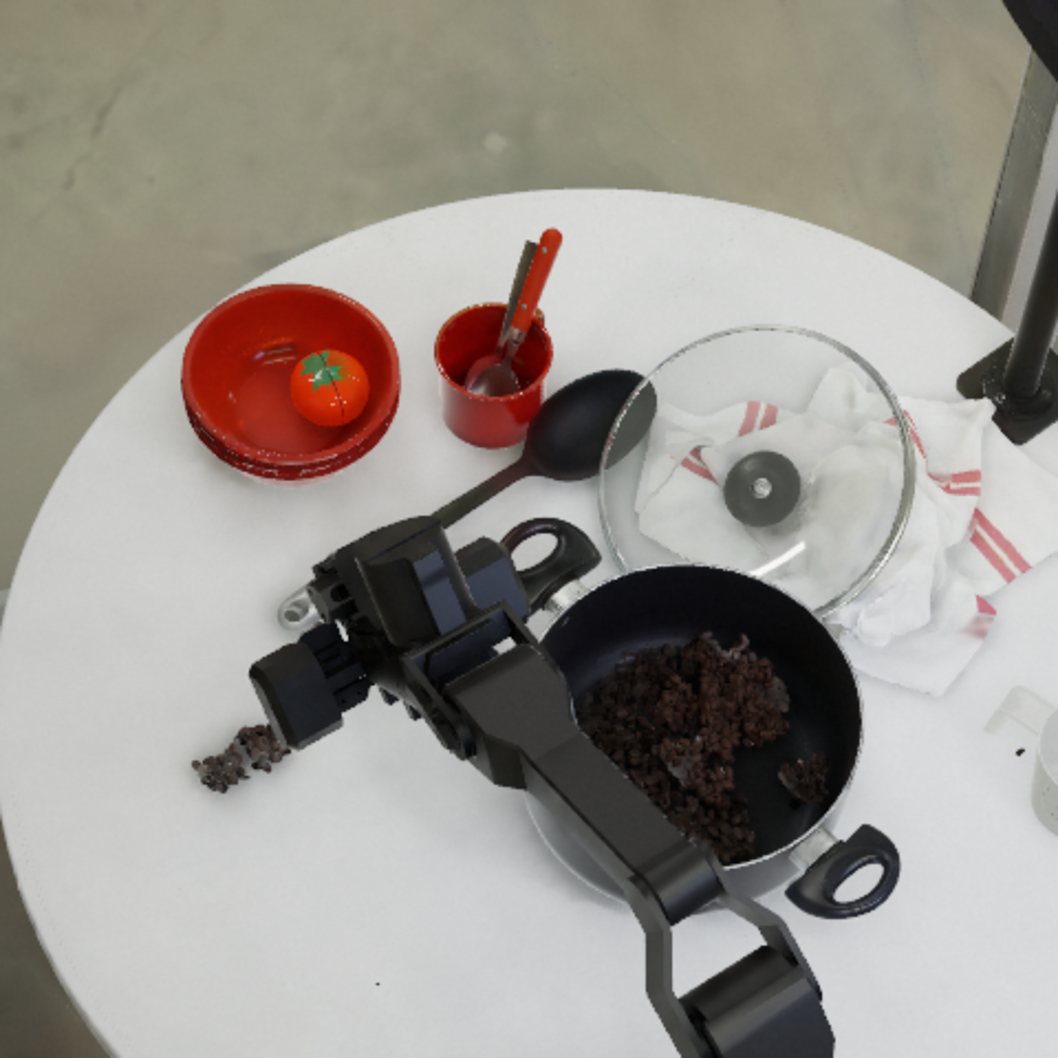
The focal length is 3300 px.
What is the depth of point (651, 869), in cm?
185.9
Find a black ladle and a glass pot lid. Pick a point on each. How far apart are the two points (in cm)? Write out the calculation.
Black ladle: pixel (576, 439), depth ≈ 254.5 cm
Glass pot lid: pixel (823, 488), depth ≈ 248.7 cm
Gap across the image ≈ 19.3 cm
Depth gap = 254.5 − 248.7 = 5.8 cm
Straight-line distance = √(gap across the image² + depth gap²) = √(19.3² + 5.8²) = 20.2 cm
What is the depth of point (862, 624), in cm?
242.3
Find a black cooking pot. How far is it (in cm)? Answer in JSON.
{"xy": [810, 673], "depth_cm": 242.2}
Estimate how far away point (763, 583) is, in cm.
237.7
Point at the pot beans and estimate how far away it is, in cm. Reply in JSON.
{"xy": [629, 715], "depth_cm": 241.5}
